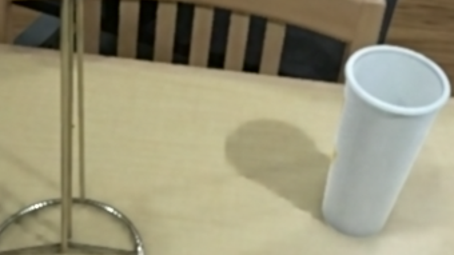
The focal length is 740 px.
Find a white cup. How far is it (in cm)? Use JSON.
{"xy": [390, 135], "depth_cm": 62.3}
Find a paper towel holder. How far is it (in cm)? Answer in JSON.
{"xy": [66, 48], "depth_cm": 51.6}
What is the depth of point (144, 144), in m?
0.769
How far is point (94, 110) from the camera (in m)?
0.797
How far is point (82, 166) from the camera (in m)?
0.660
